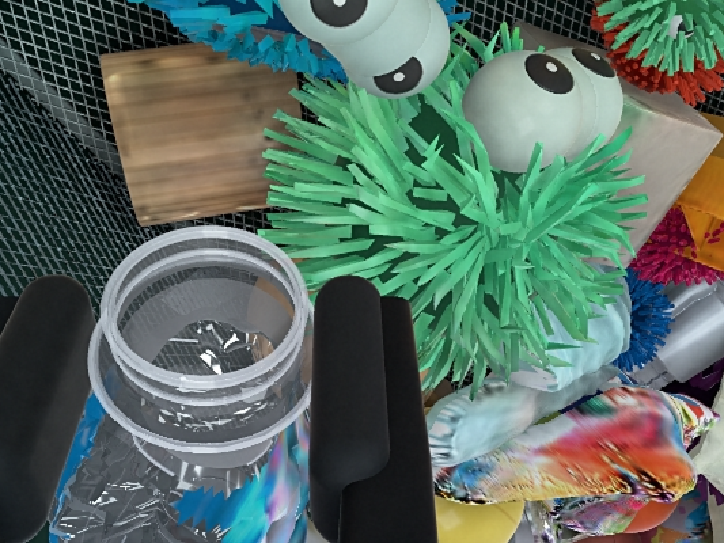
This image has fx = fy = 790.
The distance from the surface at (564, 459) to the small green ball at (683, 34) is 132 millimeters.
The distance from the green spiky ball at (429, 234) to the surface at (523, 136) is 29 millimeters.
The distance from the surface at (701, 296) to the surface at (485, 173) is 181 millimeters.
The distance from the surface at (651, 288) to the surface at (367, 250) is 160 millimeters.
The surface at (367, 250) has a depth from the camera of 182 millimeters.
